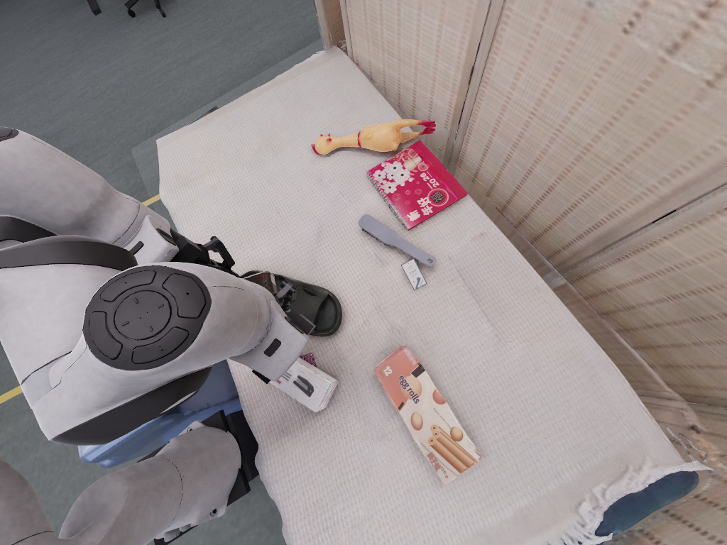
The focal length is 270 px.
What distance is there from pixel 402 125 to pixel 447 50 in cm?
18.6

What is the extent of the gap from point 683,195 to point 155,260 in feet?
2.709

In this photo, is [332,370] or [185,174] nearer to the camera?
[332,370]

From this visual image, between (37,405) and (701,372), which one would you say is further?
(701,372)

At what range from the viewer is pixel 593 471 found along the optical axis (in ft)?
1.577

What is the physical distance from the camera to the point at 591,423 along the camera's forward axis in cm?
50.2

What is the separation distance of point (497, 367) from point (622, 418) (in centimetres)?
22.6

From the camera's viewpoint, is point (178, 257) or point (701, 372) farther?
point (701, 372)

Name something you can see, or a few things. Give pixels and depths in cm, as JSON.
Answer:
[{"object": "yellow rubber chicken", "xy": [380, 140], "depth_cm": 70.3}, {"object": "red calendar", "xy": [407, 189], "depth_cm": 69.7}]

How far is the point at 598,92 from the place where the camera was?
460 mm

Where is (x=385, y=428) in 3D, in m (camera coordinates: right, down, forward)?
(0.044, 0.321, 0.548)

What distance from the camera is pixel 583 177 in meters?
0.575

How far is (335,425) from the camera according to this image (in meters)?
0.560

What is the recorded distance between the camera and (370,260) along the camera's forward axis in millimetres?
663

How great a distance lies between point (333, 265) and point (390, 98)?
25.42 inches

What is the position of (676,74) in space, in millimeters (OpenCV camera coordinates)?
(441, -278, 375)

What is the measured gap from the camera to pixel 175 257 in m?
0.365

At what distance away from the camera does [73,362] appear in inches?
7.03
